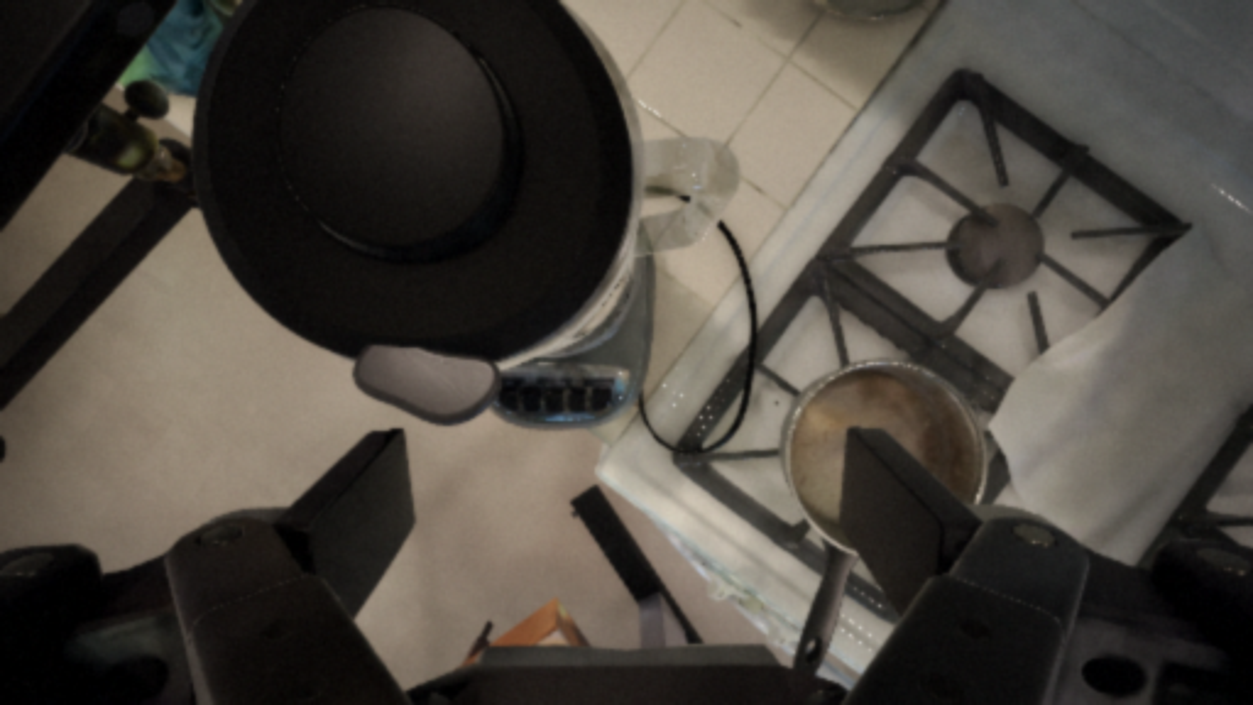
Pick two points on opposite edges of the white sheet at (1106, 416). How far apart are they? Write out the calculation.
Actual span ≈ 28.5 cm
Edge pixels: (1022, 499), (1241, 286)
Span in pixels = √((1241 - 1022)² + (499 - 286)²) = 305 px
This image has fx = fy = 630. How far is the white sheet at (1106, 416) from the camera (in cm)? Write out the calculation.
Distance = focal length · actual span / span in pixels = 630 · 28.5 / 305 = 58.9 cm
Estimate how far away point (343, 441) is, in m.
1.497
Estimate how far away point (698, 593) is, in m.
1.488
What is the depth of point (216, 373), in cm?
150.1
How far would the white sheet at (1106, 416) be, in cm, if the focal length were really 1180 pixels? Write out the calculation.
Distance = focal length · actual span / span in pixels = 1180 · 28.5 / 305 = 110.3 cm
